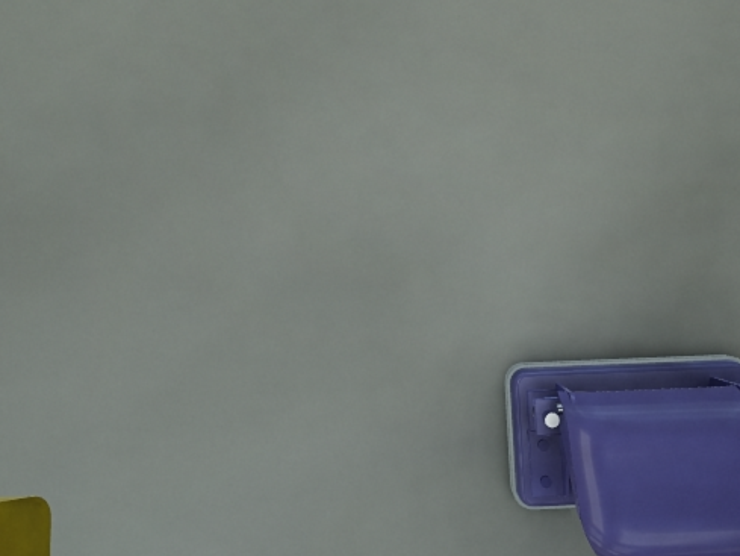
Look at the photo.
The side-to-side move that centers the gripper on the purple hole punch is 3.1 inches right.
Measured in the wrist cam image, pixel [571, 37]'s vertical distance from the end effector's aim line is 5.4 inches up.
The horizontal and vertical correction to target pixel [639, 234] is 4.0 inches right and 1.7 inches up.
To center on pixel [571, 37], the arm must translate right.
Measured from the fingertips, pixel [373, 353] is 5.8 inches away.
